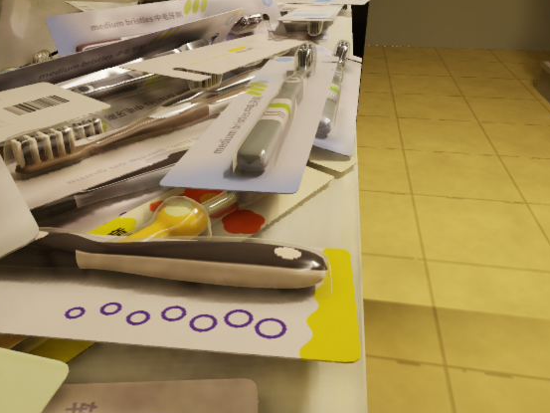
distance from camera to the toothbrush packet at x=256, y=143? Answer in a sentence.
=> From the lens, the toothbrush packet at x=256, y=143 is about 184 mm away.
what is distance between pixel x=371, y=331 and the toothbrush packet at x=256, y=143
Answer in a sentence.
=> Between pixel x=371, y=331 and the toothbrush packet at x=256, y=143, the distance is 1675 mm.
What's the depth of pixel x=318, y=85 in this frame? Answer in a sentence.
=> From the lens, pixel x=318, y=85 is about 299 mm away.
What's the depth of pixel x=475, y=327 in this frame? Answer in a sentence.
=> Measured from the camera, pixel x=475, y=327 is 1765 mm away.
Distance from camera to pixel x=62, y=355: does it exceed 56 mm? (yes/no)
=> yes
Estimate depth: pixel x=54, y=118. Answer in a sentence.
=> From the viewpoint of this photo, pixel x=54, y=118 is 229 mm away.
